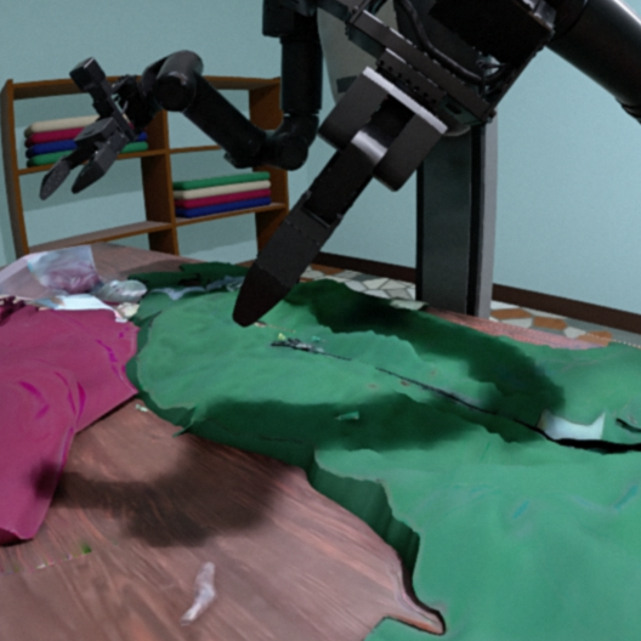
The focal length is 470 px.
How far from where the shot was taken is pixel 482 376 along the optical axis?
56.0 cm

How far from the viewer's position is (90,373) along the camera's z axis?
0.595 metres

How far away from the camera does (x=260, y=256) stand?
260mm

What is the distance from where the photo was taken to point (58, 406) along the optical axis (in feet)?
1.580

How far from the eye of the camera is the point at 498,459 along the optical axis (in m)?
0.418

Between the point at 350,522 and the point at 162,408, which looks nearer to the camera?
the point at 350,522

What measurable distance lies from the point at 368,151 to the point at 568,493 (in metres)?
0.293

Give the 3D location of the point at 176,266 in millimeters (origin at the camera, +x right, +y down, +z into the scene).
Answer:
(-406, -151, 1272)

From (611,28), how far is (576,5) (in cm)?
4.0

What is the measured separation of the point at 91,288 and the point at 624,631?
1153mm

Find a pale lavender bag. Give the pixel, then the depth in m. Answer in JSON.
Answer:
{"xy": [38, 279], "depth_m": 0.952}

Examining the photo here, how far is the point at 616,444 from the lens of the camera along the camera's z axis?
0.375 m

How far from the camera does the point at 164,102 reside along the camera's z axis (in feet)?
2.304

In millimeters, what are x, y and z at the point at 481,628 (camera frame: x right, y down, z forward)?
(101, 199, 243)

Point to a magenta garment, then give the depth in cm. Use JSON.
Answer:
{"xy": [83, 356], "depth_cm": 62.7}

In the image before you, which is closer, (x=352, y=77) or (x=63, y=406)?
(x=63, y=406)

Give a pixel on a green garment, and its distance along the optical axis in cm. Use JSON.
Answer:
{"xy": [529, 488], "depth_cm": 32.8}

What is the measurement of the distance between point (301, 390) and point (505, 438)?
23.6cm

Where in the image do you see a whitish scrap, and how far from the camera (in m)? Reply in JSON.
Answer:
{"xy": [205, 580], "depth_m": 0.306}

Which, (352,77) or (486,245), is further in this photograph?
(486,245)

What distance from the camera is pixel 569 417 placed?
44.2cm
